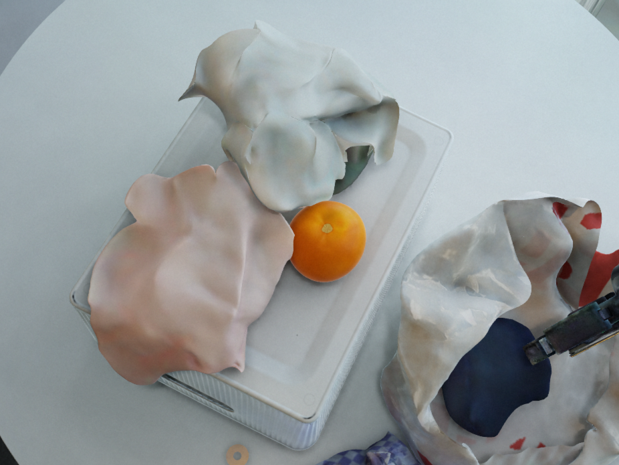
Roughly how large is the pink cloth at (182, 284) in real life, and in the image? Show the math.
True size ≈ 23.7 cm
Opposite edges: (141, 385), (233, 162)
Size in the image = √((233 − 141)² + (385 − 162)²) = 241 px
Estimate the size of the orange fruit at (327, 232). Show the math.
True size ≈ 7.8 cm
Opposite edges: (327, 200), (327, 282)
Size in the image = 282 − 200 = 82 px
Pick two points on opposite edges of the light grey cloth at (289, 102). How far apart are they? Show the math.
True size ≈ 17.4 cm
Opposite edges: (231, 30), (345, 171)
Size in the image = √((345 − 231)² + (171 − 30)²) = 181 px
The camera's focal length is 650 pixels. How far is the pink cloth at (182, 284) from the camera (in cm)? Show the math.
Distance from the camera = focal length × true size / size in the image = 650 × 23.7 / 241 = 63.9 cm
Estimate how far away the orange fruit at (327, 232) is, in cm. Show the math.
Distance from the camera = focal length × true size / size in the image = 650 × 7.8 / 82 = 61.8 cm
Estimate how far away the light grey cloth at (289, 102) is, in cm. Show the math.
Distance from the camera = focal length × true size / size in the image = 650 × 17.4 / 181 = 62.5 cm
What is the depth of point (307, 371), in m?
0.605
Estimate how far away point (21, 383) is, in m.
0.725
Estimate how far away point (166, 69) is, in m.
0.895
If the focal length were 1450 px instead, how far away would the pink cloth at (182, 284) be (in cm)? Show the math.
Distance from the camera = focal length × true size / size in the image = 1450 × 23.7 / 241 = 142.6 cm
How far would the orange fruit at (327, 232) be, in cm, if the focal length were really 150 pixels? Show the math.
Distance from the camera = focal length × true size / size in the image = 150 × 7.8 / 82 = 14.3 cm
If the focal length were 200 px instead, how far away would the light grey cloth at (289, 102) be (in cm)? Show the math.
Distance from the camera = focal length × true size / size in the image = 200 × 17.4 / 181 = 19.2 cm
